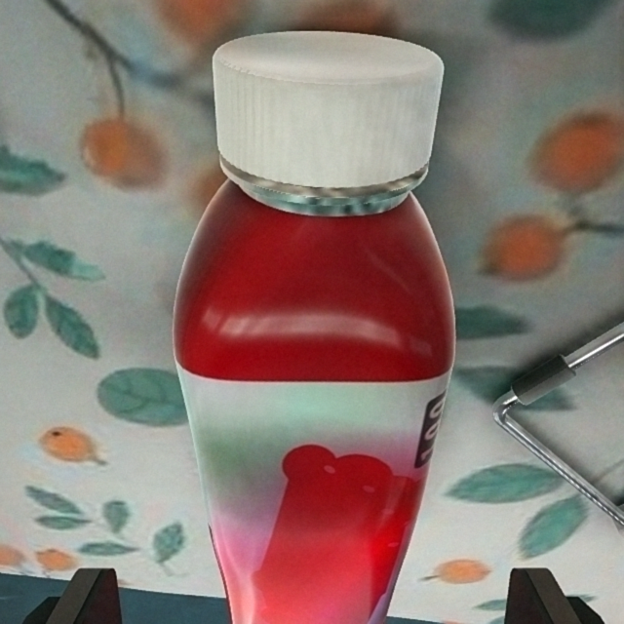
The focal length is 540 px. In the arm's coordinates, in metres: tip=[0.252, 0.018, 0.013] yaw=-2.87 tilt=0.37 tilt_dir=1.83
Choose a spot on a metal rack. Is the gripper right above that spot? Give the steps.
Metal rack: at (541, 378)
Where the gripper would land: (313, 535)
Error right in the image ≈ 0.074 m
Error up in the image ≈ 0.001 m
Image right, in the arm's axes = (cos(yaw), sin(yaw)) = (cos(-2.87), sin(-2.87)) = (-0.963, -0.268)
Image up, in the arm's axes = (-sin(yaw), cos(yaw)) = (0.268, -0.963)
Move = error right × image right + error up × image up = 0.074 × (-0.963, -0.268) + 0.001 × (0.268, -0.963) = (-0.071, -0.021) m
Goal = tip + move = (0.252, 0.018) + (-0.071, -0.021) = (0.181, -0.003) m
Distance to move = √((-0.071)² + (-0.021)²) = 0.074 m
Lined up (within 0.02 m)? 0.074 ≥ 0.02, so no
